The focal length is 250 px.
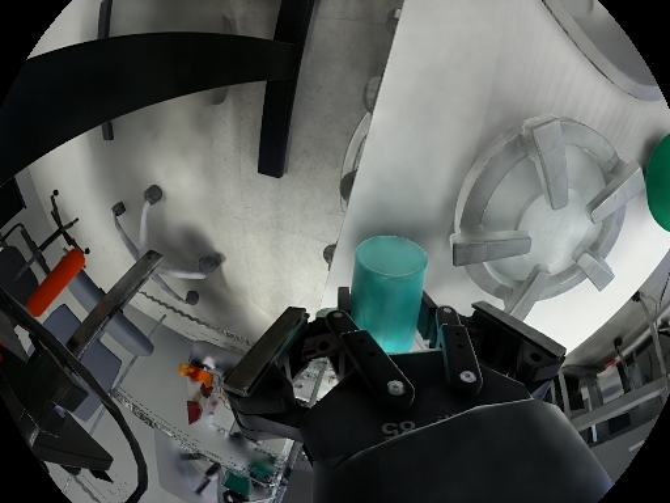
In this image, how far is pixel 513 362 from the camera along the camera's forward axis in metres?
0.10

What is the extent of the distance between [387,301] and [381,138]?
0.08m

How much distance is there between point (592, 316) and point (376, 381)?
10.08 inches

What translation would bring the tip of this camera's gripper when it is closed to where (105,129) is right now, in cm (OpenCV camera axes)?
(-96.8, -53.2, 45.6)

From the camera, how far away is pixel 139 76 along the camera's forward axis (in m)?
0.14

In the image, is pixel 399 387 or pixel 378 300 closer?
pixel 399 387

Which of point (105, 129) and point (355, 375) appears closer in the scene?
point (355, 375)

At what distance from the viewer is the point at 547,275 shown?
0.377ft

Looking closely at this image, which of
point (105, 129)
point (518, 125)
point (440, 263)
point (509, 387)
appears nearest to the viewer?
point (509, 387)

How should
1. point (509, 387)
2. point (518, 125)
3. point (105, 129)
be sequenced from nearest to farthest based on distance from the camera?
1. point (509, 387)
2. point (518, 125)
3. point (105, 129)

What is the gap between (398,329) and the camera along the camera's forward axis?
0.424 feet

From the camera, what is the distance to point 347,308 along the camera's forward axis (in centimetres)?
13.3

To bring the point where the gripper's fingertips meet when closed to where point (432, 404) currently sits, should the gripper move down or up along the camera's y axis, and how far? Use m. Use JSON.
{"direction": "down", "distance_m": 0.017}

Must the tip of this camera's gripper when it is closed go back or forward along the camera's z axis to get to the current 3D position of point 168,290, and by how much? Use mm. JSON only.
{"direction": "forward", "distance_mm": 837}

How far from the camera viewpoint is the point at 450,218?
0.14 metres

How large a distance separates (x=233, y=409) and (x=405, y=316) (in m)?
0.09

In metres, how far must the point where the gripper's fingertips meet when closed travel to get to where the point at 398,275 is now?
0.06

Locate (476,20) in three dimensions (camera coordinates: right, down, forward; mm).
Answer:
(66, -108, 67)

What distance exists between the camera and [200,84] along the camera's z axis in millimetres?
229

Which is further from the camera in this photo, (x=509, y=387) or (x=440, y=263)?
(x=440, y=263)

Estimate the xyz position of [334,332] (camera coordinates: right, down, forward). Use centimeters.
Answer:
(0.0, 3.6, 10.9)

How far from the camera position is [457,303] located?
18.0cm

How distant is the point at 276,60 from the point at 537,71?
17.41 inches

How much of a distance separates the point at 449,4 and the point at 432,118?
63 mm

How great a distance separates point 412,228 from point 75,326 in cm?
137.9

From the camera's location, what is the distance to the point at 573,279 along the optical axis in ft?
0.40

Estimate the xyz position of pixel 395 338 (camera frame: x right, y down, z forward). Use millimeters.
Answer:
(34, 49, 133)
